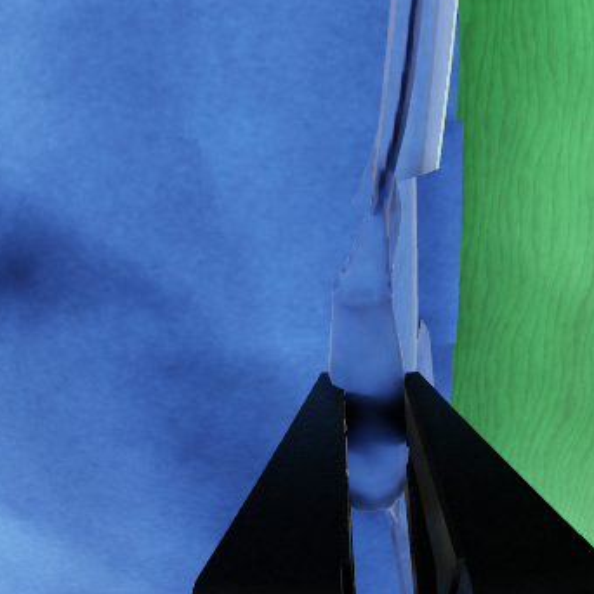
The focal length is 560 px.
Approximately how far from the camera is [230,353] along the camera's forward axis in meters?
0.187

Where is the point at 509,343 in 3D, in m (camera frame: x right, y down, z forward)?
(0.080, 0.019, 0.200)

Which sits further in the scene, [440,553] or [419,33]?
[419,33]

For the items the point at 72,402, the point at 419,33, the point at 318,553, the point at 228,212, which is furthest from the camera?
the point at 72,402

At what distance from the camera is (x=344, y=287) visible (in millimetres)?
94

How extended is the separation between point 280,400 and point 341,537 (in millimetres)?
150

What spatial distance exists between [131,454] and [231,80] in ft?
0.455

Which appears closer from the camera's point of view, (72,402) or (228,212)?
(228,212)

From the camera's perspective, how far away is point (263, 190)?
6.53 inches

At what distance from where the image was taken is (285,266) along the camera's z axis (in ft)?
0.576

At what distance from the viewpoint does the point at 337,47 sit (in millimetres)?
151

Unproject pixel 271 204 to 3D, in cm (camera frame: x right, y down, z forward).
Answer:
(-0.8, -2.8, 16.8)

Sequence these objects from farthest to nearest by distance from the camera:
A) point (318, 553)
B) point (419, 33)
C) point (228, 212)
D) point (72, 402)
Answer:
point (72, 402) > point (228, 212) > point (419, 33) > point (318, 553)

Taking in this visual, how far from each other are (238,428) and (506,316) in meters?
0.106

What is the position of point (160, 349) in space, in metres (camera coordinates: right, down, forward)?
(-0.046, 0.019, 0.184)

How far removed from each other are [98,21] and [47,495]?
0.593ft

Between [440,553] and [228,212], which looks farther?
[228,212]

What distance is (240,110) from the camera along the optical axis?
0.514 ft

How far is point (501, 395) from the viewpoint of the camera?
0.686ft

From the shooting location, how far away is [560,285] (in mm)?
193

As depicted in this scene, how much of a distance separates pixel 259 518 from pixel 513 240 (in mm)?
160

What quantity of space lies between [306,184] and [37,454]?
147 mm

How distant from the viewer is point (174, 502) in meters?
0.211
